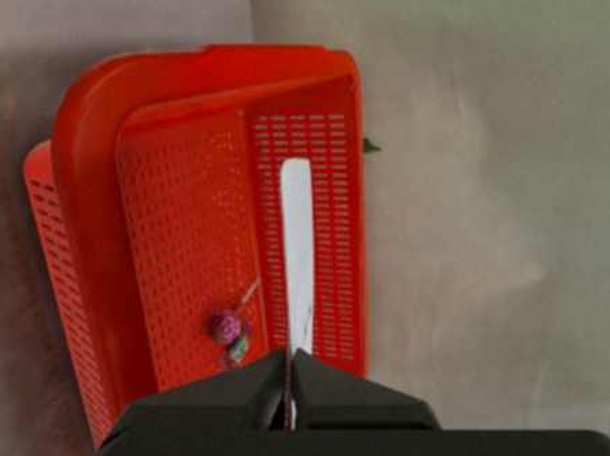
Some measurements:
The pink lollipop sits thirty-three centimetres from the camera.
To center on the red plastic basket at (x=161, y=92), the arm must translate left.
Measured from the camera, the red plastic basket is fifteen centimetres away.
Relative to the end effector, the pink lollipop falls on the left.
